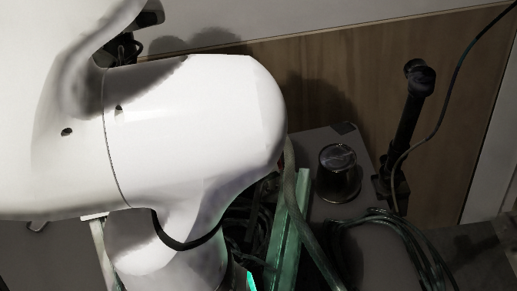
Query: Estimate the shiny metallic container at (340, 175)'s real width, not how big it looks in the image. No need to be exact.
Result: That'd be about 6 centimeters.
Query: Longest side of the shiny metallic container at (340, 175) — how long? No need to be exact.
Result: Probably 9 centimeters.
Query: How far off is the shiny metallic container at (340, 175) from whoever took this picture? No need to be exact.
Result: The depth is 81 centimeters.
